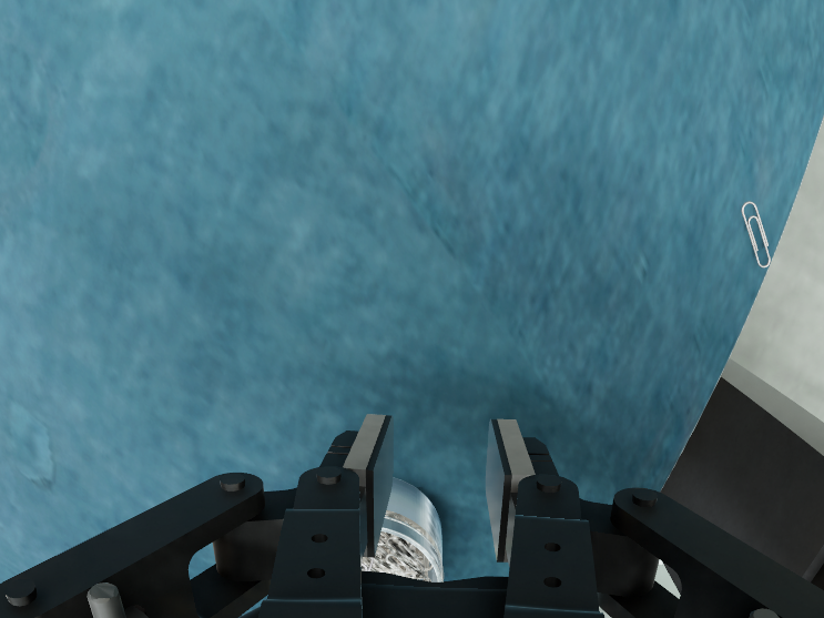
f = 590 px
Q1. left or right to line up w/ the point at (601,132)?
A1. Right.

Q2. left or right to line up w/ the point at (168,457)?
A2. Left.

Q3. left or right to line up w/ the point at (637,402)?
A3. Right.

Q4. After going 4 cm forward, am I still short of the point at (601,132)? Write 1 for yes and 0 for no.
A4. 1

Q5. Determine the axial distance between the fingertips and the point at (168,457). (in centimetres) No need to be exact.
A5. 8 cm.

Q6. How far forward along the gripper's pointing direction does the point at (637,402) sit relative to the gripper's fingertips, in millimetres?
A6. 83 mm.

